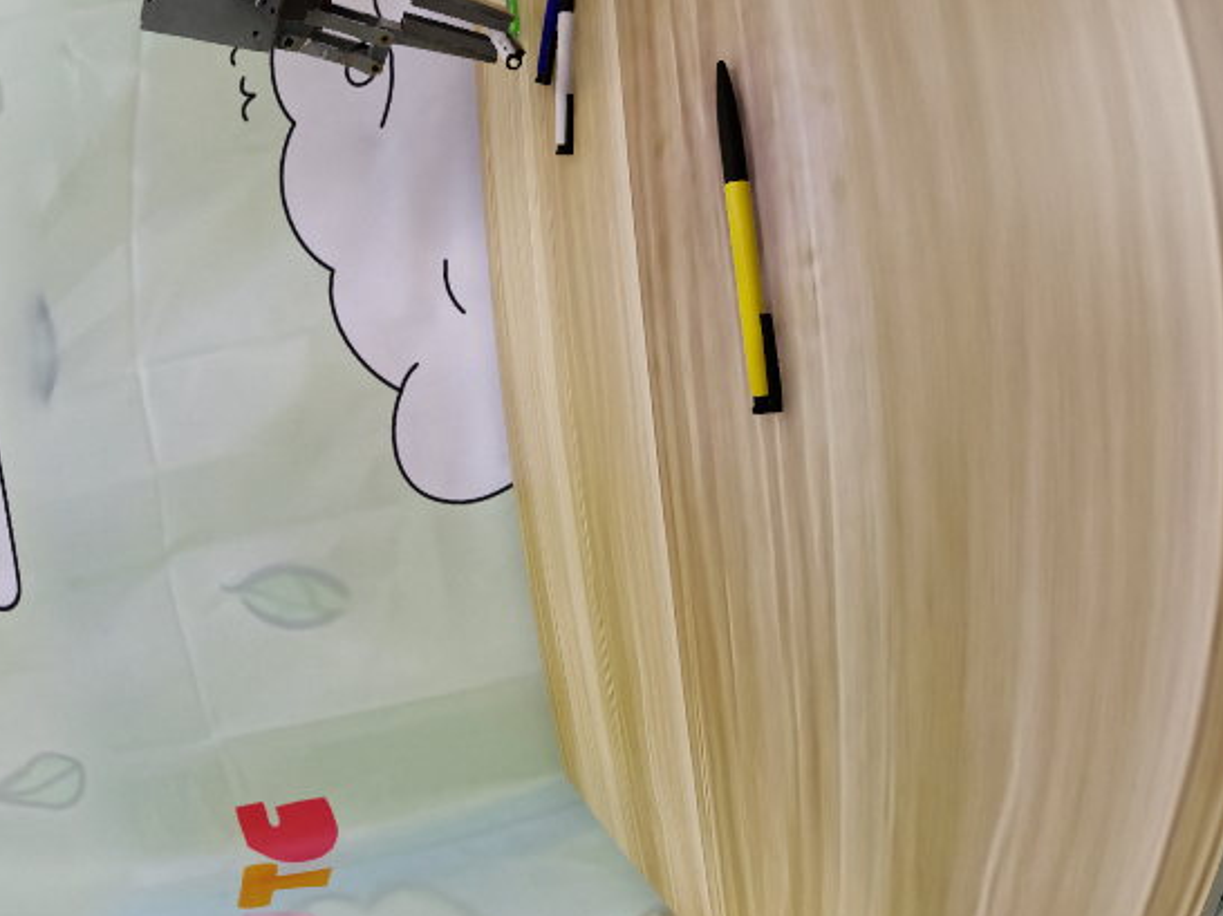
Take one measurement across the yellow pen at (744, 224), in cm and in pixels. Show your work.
Real size ≈ 14.0 cm
Opposite edges: (725, 63), (768, 413)
Apparent size = √((768 − 725)² + (413 − 63)²) = 353 px
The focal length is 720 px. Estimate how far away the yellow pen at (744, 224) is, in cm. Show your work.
Depth = focal length × real size / apparent size = 720 × 14.0 / 353 = 28.6 cm
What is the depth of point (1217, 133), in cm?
12.0
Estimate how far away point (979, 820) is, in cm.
19.3
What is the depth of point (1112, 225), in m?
0.15
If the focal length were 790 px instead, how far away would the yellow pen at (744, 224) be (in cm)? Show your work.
Depth = focal length × real size / apparent size = 790 × 14.0 / 353 = 31.3 cm
